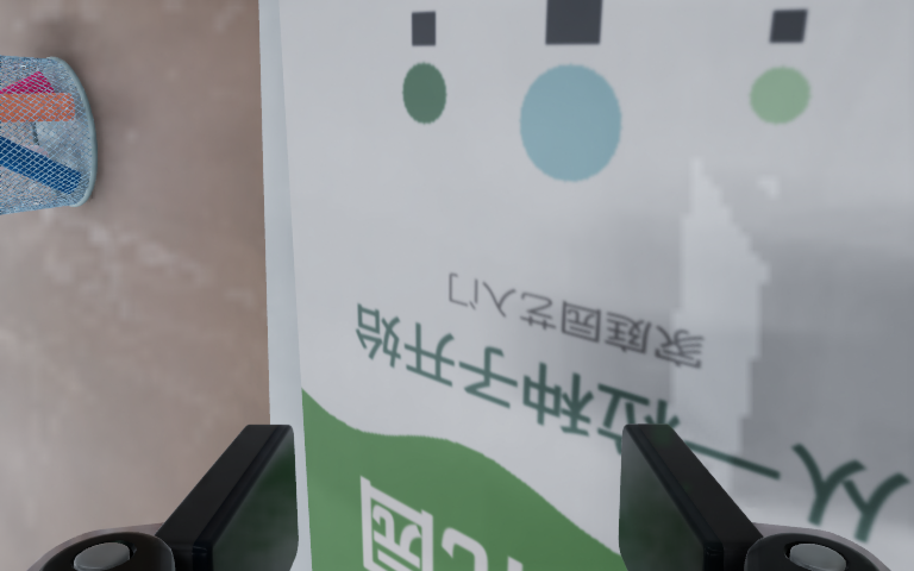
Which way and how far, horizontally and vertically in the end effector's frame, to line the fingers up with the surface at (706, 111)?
Right by 3.9 centimeters; up by 5.9 centimeters.
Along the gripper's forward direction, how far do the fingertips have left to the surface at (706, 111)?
Around 0.7 centimeters.
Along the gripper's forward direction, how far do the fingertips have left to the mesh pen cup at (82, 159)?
Around 28.1 centimeters.
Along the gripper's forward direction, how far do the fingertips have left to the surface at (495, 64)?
Around 3.3 centimeters.
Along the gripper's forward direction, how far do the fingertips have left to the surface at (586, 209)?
Around 2.2 centimeters.
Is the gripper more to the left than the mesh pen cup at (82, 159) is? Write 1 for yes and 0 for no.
0
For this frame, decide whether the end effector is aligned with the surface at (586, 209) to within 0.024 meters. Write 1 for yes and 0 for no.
0
